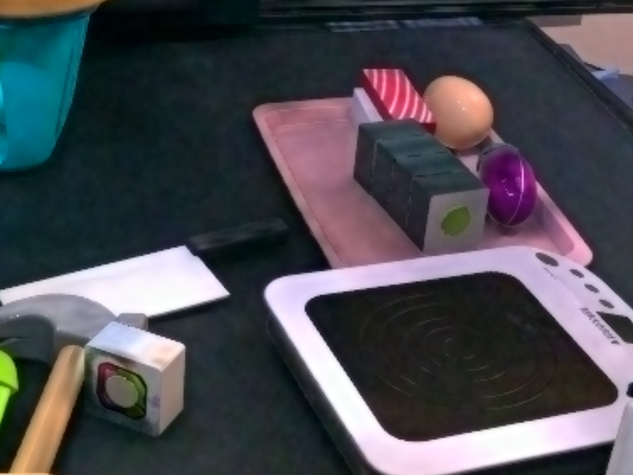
Input: Judging from the image, how far is the spot at (554, 415) from the toy cooker near (534, 376)?
Output: 28 millimetres.
Input: What's the distance from my viewpoint to the toy cooker near (534, 376)?
Output: 594 millimetres.
Input: How far is the spot at (79, 290) from where the picture was taken?
Output: 676 millimetres.
Input: What's the depth to the spot at (443, 226)?
Output: 733 millimetres.
Input: Which has more distance from the camera: the spot at (379, 275) or the spot at (554, 415)?
Output: The spot at (379, 275).
Input: For the spot at (569, 432) and the spot at (351, 241), which is farther from the camera?
Output: The spot at (351, 241).
Input: Please tell me the depth of the spot at (478, 339) as seen from the camera.
Output: 616 millimetres.
